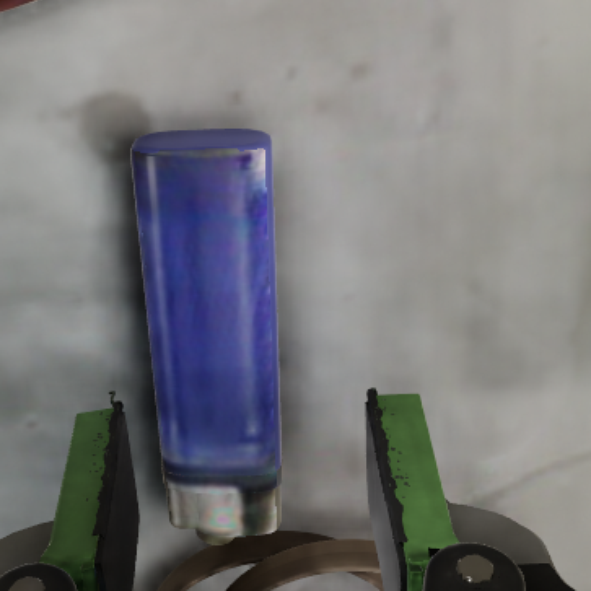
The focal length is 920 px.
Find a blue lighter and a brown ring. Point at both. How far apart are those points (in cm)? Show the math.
Blue lighter: pixel (238, 492), depth ~ 17.9 cm
Brown ring: pixel (269, 570), depth ~ 18.7 cm
Offset in the image plane ~ 1.9 cm
Depth offset = 18.7 - 17.9 = 0.8 cm
Straight-line distance = sqrt(offset in the image plane**2 + depth offset**2) = sqrt(1.9**2 + 0.8**2) = 2.1 cm
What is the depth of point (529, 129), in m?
0.16
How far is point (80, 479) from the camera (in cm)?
13.8
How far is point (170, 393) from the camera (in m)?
0.17
